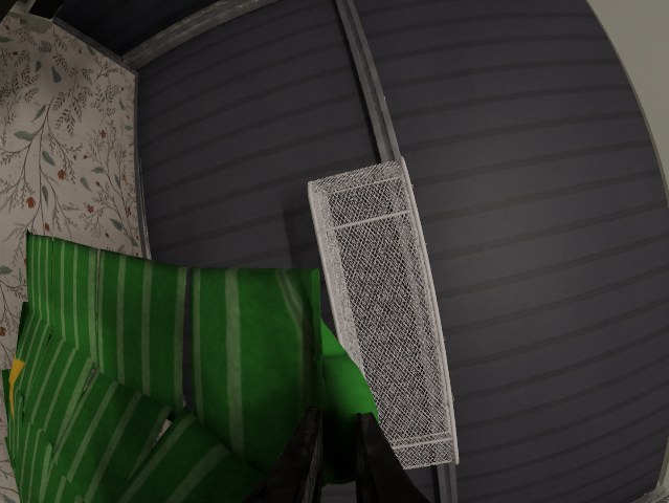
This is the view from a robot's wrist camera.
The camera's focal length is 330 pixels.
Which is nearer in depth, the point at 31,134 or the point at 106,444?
point at 106,444
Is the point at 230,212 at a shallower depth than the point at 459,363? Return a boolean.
False
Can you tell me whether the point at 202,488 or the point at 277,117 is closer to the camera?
point at 202,488
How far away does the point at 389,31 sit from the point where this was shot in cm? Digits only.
47.8
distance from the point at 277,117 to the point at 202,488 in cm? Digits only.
52.3
